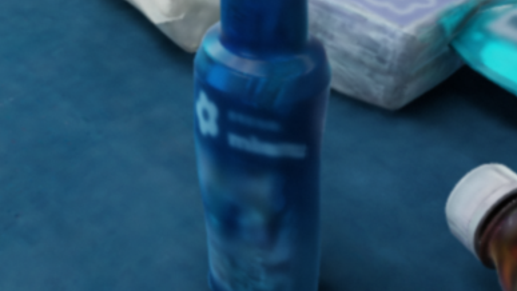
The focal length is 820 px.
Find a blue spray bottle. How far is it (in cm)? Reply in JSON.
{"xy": [270, 262], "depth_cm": 25.4}
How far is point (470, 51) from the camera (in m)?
0.36
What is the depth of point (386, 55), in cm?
35.8
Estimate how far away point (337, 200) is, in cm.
32.8
